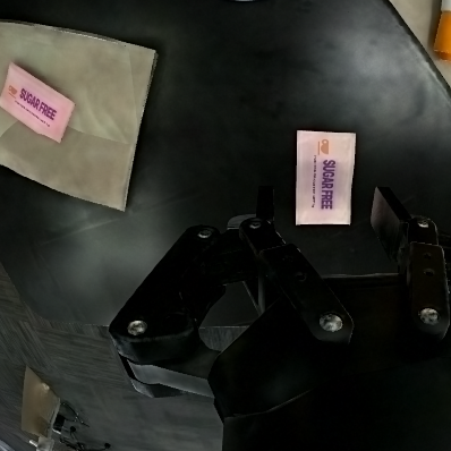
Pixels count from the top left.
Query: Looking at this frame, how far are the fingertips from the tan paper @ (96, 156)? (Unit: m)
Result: Roughly 0.143 m.
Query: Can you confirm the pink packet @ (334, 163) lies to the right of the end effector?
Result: Yes
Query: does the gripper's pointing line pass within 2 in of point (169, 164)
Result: No
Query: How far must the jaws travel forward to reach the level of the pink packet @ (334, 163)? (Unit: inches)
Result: 1.3 in.
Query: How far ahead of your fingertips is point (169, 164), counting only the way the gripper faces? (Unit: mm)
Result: Approximately 38 mm.
